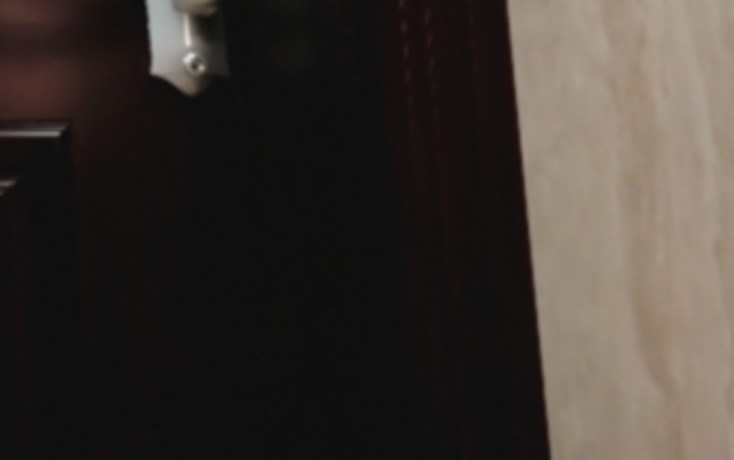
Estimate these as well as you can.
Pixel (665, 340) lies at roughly 39.7 centimetres from the camera.
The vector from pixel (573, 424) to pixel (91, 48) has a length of 31.5 centimetres.
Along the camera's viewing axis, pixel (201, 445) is 38.0 centimetres out.
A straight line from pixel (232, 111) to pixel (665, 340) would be 26.2 centimetres long.
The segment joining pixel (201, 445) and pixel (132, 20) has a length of 24.1 centimetres.
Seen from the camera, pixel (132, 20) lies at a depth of 38.8 centimetres.
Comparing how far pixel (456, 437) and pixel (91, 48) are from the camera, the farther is pixel (91, 48).
